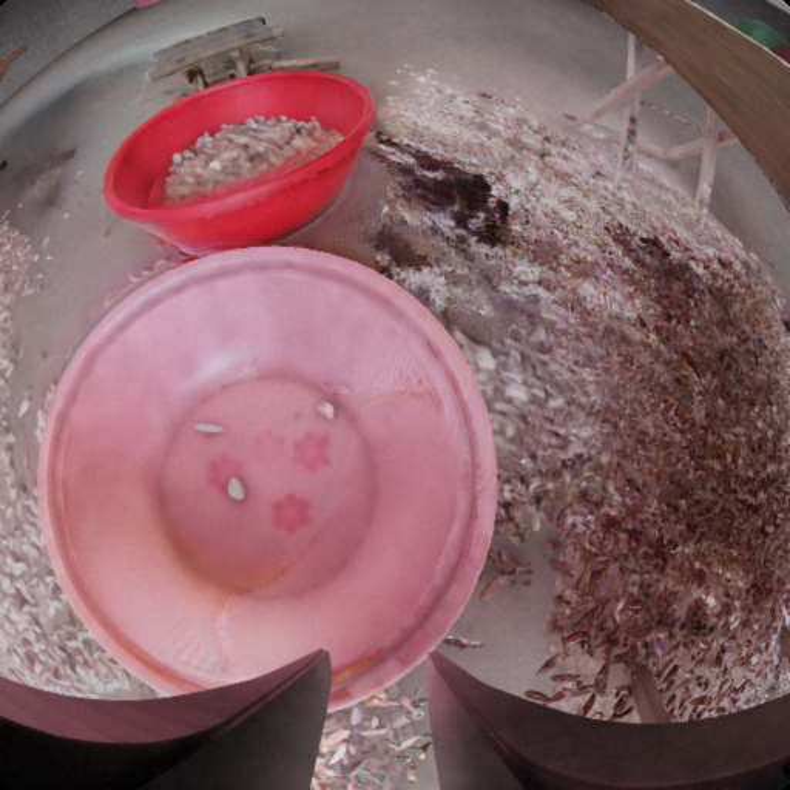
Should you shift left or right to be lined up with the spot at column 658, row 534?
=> right
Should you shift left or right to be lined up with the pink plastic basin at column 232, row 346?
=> left
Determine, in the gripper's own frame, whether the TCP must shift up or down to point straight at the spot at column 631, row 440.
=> down
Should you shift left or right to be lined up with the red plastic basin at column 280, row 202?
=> left
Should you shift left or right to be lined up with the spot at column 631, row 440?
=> right
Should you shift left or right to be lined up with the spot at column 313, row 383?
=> left
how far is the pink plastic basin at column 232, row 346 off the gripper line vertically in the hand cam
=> up: 47 millimeters
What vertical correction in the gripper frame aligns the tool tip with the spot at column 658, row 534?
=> down: 135 millimeters
